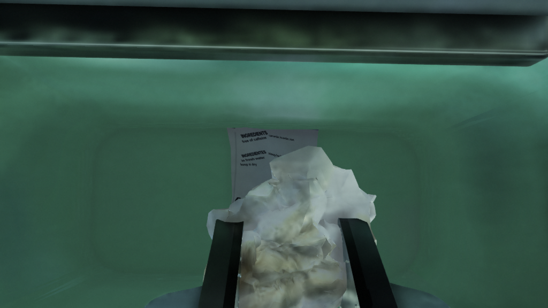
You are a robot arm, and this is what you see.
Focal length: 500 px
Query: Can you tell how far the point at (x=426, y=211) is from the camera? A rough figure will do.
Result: roughly 33 centimeters
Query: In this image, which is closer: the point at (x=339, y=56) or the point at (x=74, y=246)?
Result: the point at (x=339, y=56)
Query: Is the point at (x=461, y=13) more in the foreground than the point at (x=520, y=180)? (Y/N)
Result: Y
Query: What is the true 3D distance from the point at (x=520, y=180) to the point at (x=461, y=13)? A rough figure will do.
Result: roughly 11 centimeters
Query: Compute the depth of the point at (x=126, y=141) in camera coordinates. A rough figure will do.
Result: roughly 34 centimeters
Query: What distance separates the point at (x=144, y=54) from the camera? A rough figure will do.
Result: roughly 14 centimeters
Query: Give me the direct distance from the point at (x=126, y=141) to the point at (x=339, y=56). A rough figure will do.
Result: roughly 24 centimeters
